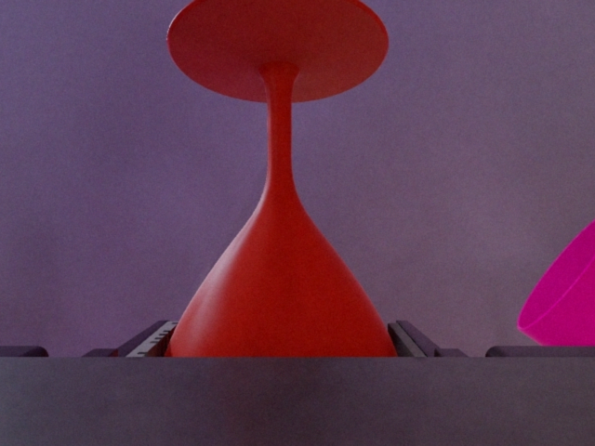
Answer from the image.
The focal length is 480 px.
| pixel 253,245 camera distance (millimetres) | 138 |
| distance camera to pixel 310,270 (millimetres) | 132 |
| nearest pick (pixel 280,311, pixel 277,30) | pixel 280,311 |
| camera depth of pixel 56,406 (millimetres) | 50 |
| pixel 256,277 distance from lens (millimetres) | 129 |
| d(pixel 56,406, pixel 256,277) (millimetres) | 80 |
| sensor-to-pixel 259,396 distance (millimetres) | 53 |
